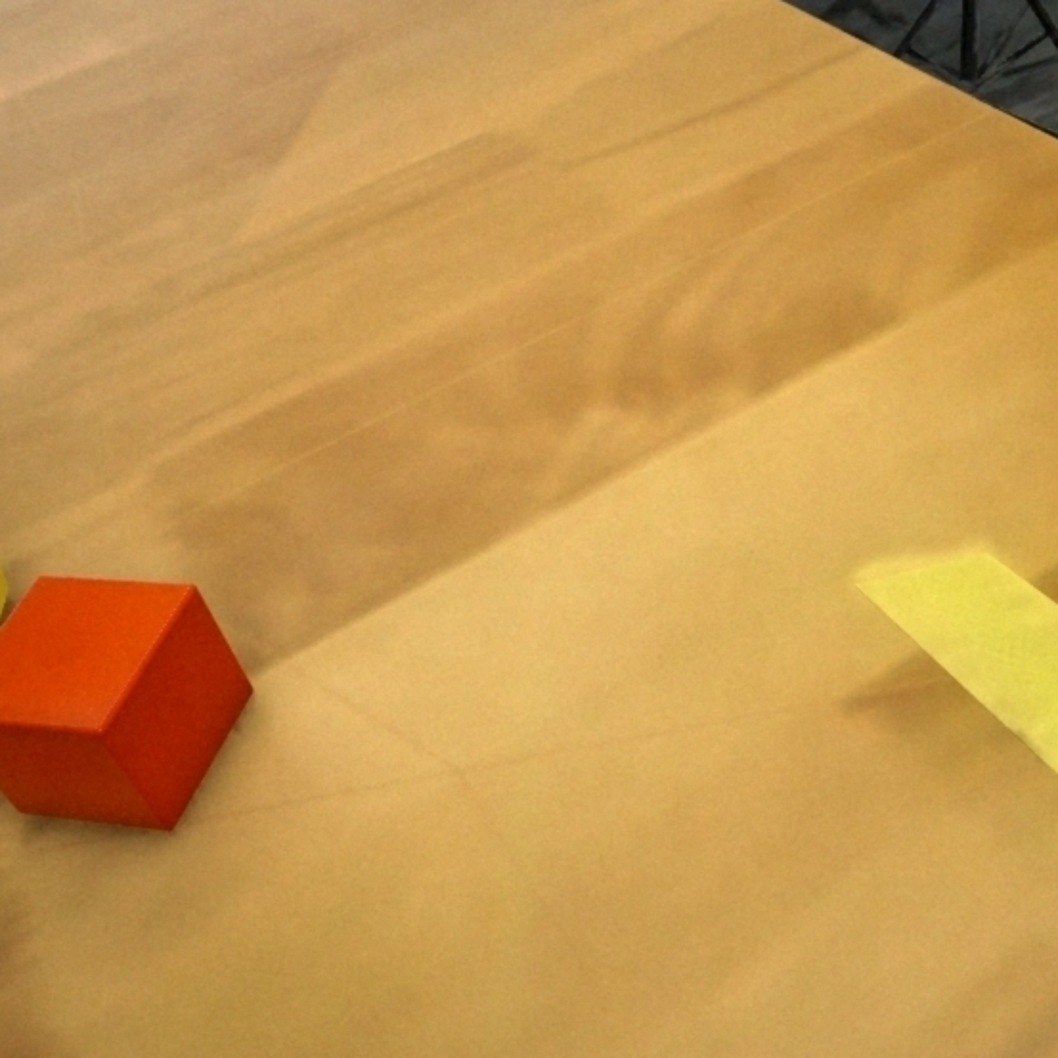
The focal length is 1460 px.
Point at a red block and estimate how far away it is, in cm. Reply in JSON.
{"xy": [129, 722], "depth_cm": 23.3}
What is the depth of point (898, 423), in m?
0.29
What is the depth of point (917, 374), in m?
0.30
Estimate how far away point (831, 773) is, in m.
0.23
